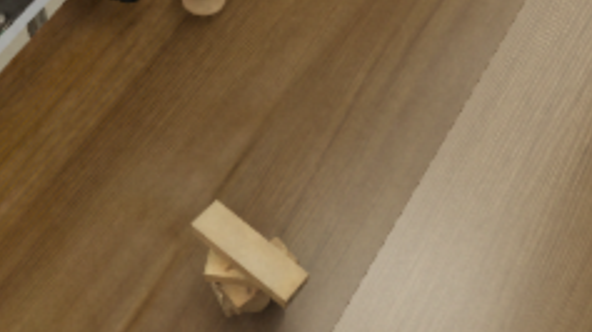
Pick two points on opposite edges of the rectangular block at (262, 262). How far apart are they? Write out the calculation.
Physical size ≈ 9.7 cm
Edges: (202, 214), (299, 293)
Apparent size = sqrt((299 - 202)^2 + (293 - 214)^2) = 125 px
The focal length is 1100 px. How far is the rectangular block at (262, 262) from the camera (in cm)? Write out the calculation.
Depth = focal length * physical size / apparent size = 1100 * 9.7 / 125 = 85.4 cm
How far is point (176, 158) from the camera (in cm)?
97.2
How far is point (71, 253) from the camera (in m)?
0.915
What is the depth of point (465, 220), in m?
0.814
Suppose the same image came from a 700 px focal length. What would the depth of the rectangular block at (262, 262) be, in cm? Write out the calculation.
Depth = focal length * physical size / apparent size = 700 * 9.7 / 125 = 54.3 cm
